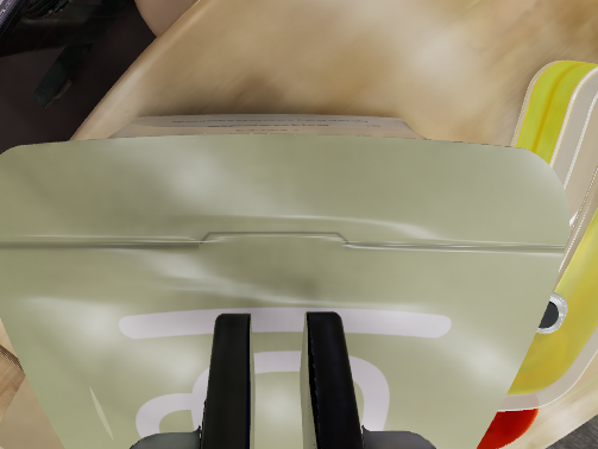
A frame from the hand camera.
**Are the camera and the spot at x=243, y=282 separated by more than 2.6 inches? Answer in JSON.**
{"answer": true}

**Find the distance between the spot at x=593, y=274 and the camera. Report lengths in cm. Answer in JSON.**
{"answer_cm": 26.0}

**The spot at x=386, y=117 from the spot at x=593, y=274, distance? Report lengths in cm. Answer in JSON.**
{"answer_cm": 19.3}

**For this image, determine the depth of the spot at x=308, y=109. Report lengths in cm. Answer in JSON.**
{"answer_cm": 23.5}

